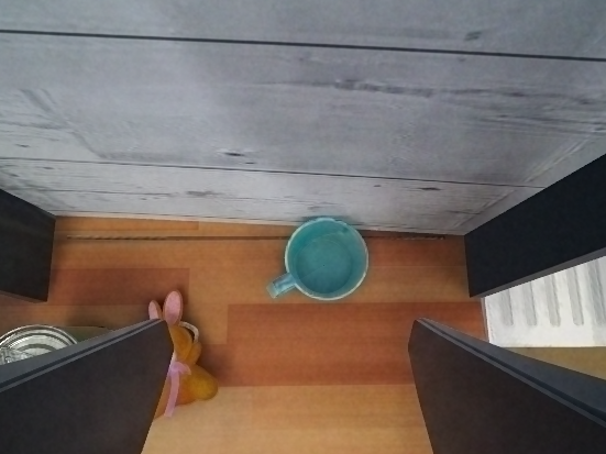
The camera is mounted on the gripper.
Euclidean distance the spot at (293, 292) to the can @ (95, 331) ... 141 millimeters
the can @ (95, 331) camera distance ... 298 millimeters
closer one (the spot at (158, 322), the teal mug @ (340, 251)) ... the spot at (158, 322)
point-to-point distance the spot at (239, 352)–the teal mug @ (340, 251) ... 109 millimeters
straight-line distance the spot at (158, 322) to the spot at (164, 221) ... 264 millimeters
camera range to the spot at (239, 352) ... 326 millimeters
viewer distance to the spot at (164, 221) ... 349 millimeters
